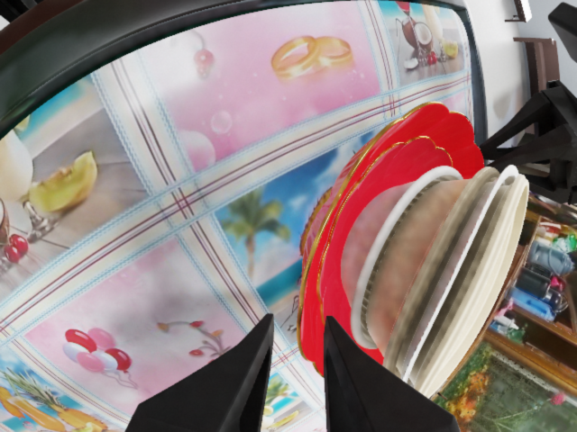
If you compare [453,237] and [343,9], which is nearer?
[453,237]

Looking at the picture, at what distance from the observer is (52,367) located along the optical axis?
9.4cm

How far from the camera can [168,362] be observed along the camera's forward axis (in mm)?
136

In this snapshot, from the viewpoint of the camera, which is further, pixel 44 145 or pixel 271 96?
pixel 271 96

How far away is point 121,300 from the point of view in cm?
11.1

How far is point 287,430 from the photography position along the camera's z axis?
0.801ft

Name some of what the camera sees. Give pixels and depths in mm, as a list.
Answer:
- white bowl (370, 225): 138 mm

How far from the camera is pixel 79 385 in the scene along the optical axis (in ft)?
0.35

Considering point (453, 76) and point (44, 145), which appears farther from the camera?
point (453, 76)

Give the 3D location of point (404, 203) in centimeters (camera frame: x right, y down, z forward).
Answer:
(5.7, -0.6, 11.7)

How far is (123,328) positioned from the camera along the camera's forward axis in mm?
115

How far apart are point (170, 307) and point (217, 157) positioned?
0.283ft

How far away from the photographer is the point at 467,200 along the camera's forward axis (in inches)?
3.55

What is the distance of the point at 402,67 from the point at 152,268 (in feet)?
0.66

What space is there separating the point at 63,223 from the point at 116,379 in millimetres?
113

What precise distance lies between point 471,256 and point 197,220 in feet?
0.40

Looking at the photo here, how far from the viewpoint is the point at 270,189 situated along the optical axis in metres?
0.14

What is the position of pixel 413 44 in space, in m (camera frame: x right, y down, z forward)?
(0.092, -0.126, 0.144)
